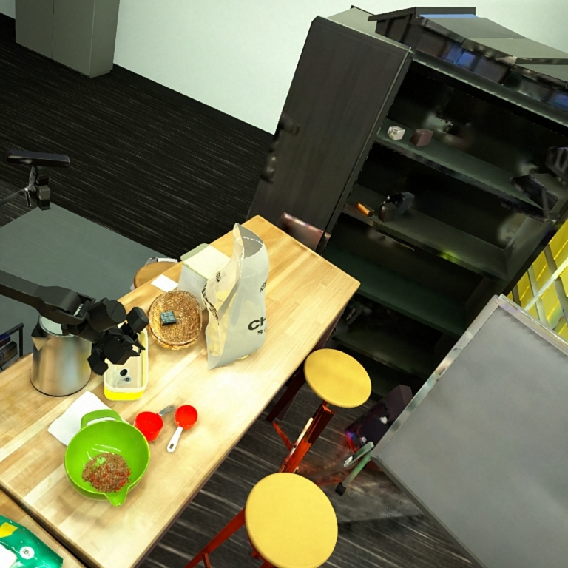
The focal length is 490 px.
The photo places the green bowl seen at (x=122, y=438) at a depth of 1.2m.
The stool seen at (x=320, y=374) lies at roughly 2.1m from the camera.
Straight-line distance, the brown basket seen at (x=181, y=336) to the stool seen at (x=320, y=374): 0.8m.
